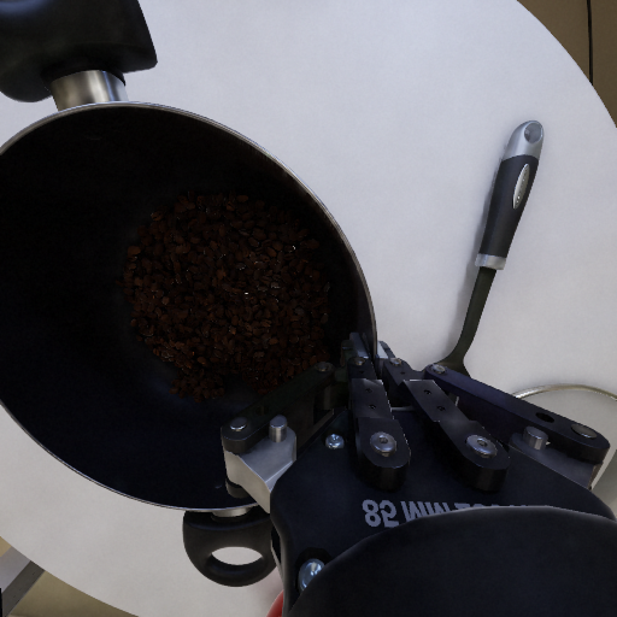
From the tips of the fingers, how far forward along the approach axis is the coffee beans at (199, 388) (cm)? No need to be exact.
7 centimeters.
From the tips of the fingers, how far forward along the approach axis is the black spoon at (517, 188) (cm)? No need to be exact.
9 centimeters.
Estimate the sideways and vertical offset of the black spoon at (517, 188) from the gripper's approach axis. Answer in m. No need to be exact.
0.15 meters to the right, 0.11 meters up.
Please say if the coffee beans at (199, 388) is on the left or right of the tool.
Left.
